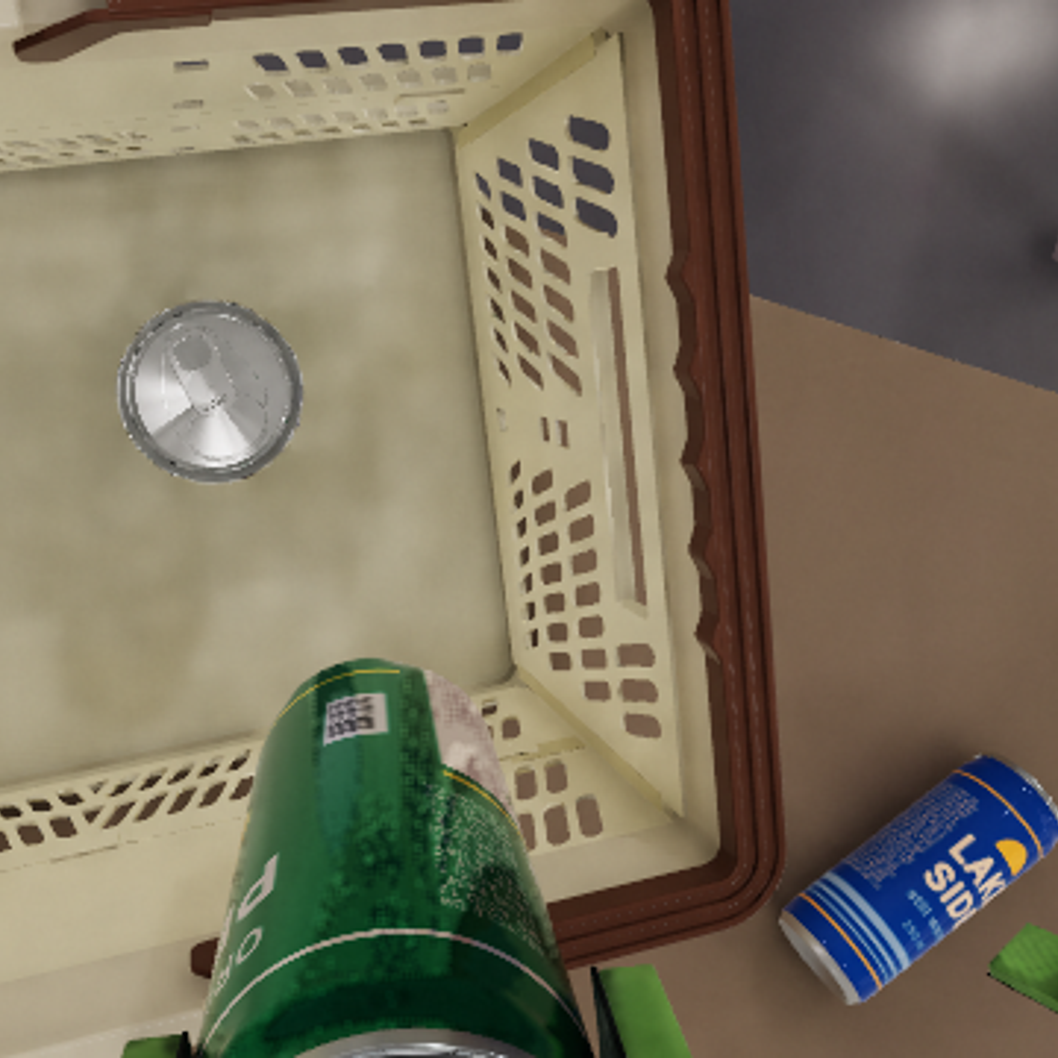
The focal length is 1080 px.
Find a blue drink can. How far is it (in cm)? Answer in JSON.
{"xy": [841, 921], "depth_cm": 50.4}
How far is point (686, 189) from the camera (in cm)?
25.5
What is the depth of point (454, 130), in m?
0.434
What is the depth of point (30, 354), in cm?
41.7
